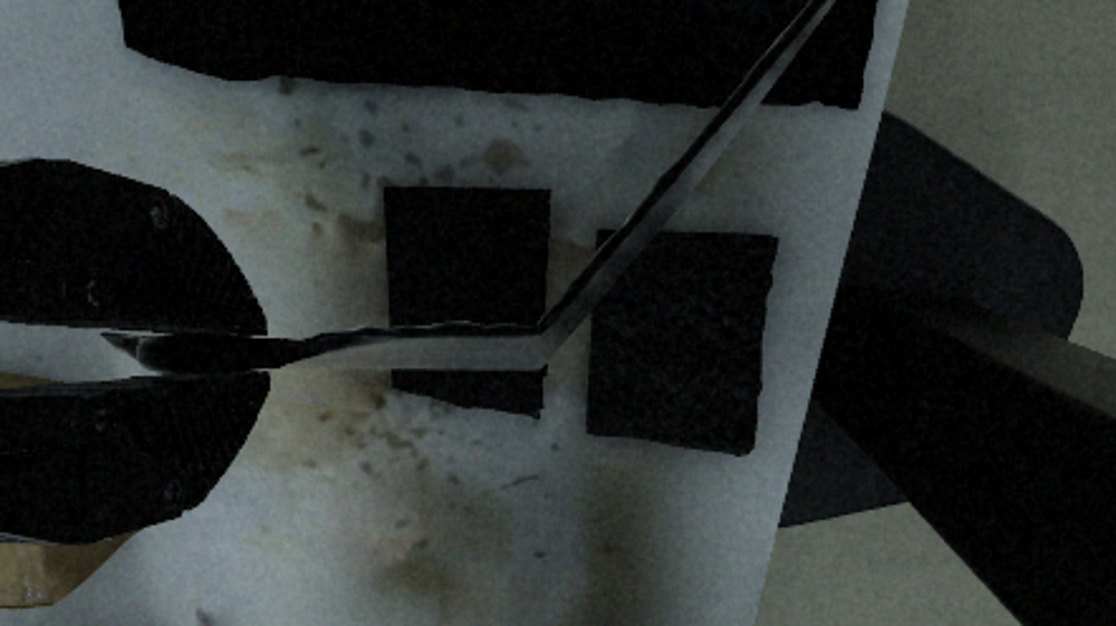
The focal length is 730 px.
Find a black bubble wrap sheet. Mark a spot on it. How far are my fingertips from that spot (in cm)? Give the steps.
Where the fingertips would meet: at (221, 353), depth ≈ 18.8 cm
Black bubble wrap sheet: at (705, 389), depth ≈ 45.1 cm
Ahead = object depth - fingertip depth = 45.1 - 18.8 = 26.3 cm
Right of the fingertips ≈ 19.0 cm
Down from the fingertips ≈ -0.2 cm
Straight-line distance = sqrt(ahead^2 + right^2 + down^2) = sqrt(26.3^2 + 19.0^2 + (-0.2)^2) = 32.4 cm
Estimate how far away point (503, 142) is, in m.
0.44
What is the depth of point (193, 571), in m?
0.56
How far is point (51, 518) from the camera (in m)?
0.11
